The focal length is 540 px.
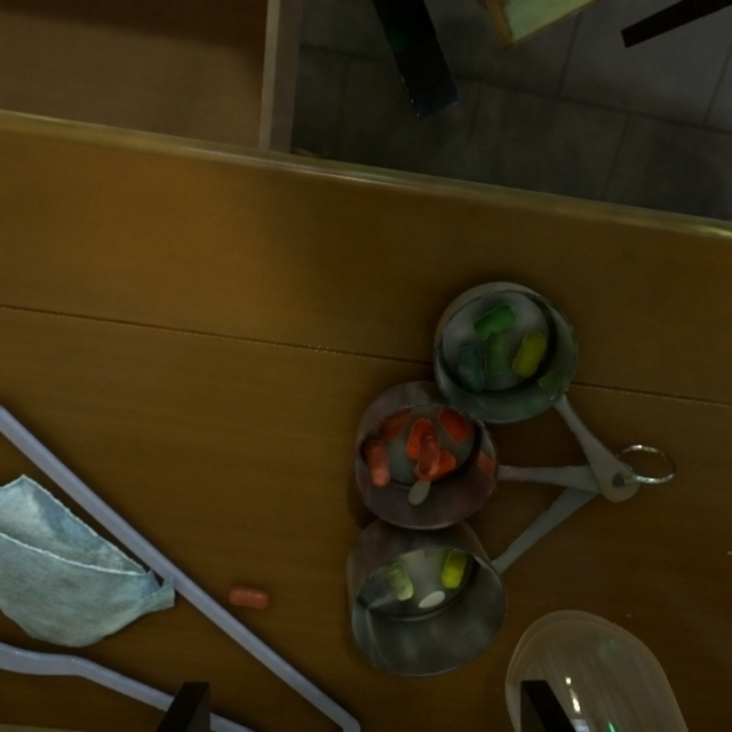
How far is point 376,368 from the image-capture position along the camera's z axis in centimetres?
27.6

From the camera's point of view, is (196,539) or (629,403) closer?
(629,403)

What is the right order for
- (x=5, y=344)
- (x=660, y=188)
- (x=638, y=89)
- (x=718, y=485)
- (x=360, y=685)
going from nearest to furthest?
(x=5, y=344) < (x=718, y=485) < (x=360, y=685) < (x=638, y=89) < (x=660, y=188)

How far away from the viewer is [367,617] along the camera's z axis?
31.3cm

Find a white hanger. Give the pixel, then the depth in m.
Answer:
(305, 691), 0.351 m

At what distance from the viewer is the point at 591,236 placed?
9.92 inches

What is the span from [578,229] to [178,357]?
20.4cm

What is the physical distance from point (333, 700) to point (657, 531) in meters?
0.24

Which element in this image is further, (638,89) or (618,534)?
(638,89)

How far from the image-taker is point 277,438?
29.1 cm

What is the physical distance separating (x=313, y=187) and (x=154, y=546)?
0.22m

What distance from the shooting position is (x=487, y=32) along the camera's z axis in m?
0.98

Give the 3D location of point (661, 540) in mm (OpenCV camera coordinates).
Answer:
(174, 102, 317)

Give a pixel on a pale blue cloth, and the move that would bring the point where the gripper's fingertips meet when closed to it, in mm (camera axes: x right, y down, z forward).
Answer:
(70, 582), offset (-162, 23, 135)

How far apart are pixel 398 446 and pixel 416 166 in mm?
886

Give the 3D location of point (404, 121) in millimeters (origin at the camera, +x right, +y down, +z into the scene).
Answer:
(73, -466, 1029)

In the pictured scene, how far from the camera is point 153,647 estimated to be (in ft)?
1.14

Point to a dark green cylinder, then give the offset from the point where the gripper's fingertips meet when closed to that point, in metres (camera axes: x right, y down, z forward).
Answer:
(475, 379), offset (0.054, -0.090, 0.103)

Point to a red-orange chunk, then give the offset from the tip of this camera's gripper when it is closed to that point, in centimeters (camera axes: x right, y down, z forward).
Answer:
[446,418], offset (4.2, -7.0, 11.4)

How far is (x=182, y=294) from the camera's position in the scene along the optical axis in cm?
26.1

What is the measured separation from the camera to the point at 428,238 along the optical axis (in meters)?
0.25
